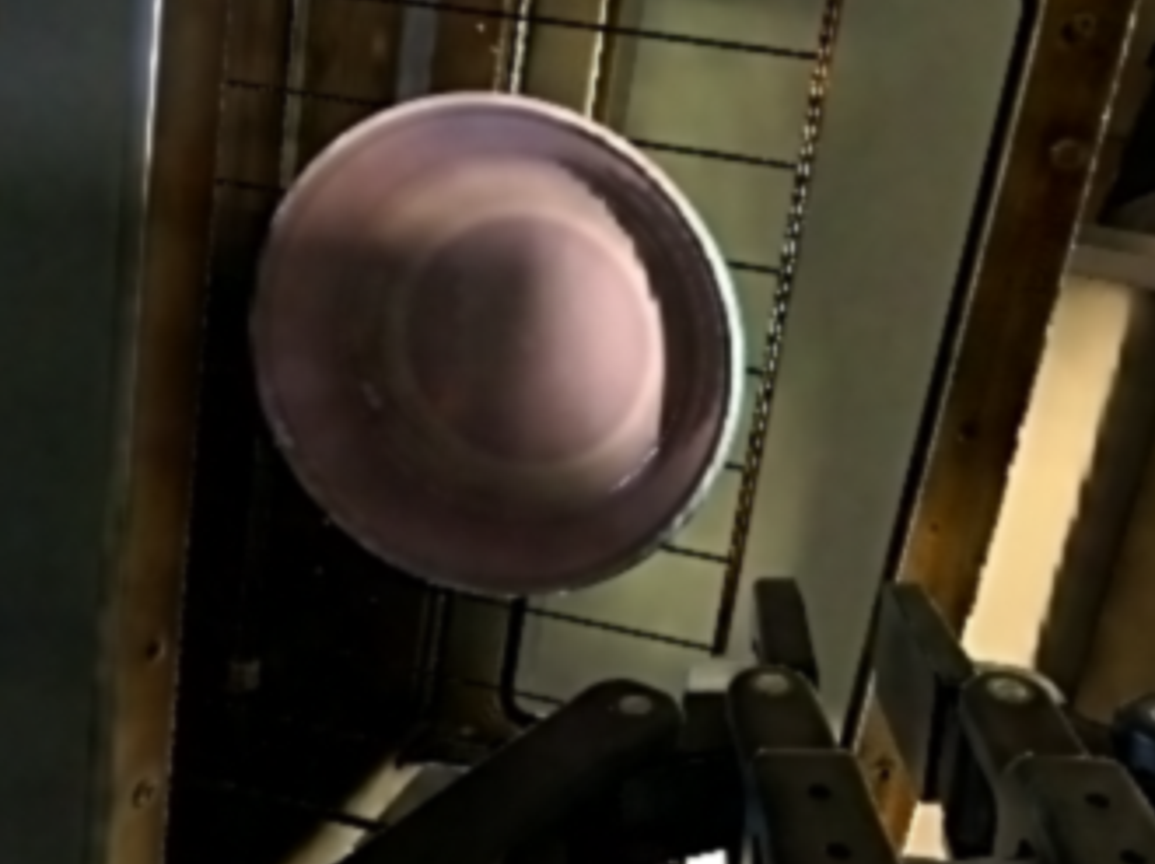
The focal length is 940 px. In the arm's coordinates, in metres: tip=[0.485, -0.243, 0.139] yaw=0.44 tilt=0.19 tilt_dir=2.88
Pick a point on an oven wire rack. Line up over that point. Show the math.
Oven wire rack: at (768, 379)
Going straight down, the gripper lands at: (819, 476)
Gap right in the picture ≈ -0.017 m
Gap up in the picture ≈ 0.039 m
Picture right, in the arm's axes = (cos(yaw), sin(yaw)) = (cos(0.44), sin(0.44)) = (0.905, 0.426)
Picture up, in the arm's axes = (-sin(yaw), cos(yaw)) = (-0.426, 0.905)
Move = gap right × picture right + gap up × picture up = -0.017 × (0.905, 0.426) + 0.039 × (-0.426, 0.905) = (-0.032, 0.028) m
New position = tip + move = (0.485, -0.243) + (-0.032, 0.028) = (0.453, -0.215) m
Distance to move = √((-0.032)² + 0.028²) = 0.043 m
Lined up to begin with (within 0.02 m)? 0.043 ≥ 0.02, so no
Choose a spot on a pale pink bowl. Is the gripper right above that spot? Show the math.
Pale pink bowl: at (586, 334)
Going straight down, the gripper lands at: (819, 476)
Gap right in the picture ≈ -0.065 m
Gap up in the picture ≈ 0.049 m
Picture right, in the arm's axes = (cos(yaw), sin(yaw)) = (cos(0.44), sin(0.44)) = (0.905, 0.426)
Picture up, in the arm's axes = (-sin(yaw), cos(yaw)) = (-0.426, 0.905)
Move = gap right × picture right + gap up × picture up = -0.065 × (0.905, 0.426) + 0.049 × (-0.426, 0.905) = (-0.080, 0.017) m
New position = tip + move = (0.485, -0.243) + (-0.080, 0.017) = (0.405, -0.226) m
Distance to move = √((-0.080)² + 0.017²) = 0.082 m
Lined up (within 0.02 m)? 0.082 ≥ 0.02, so no
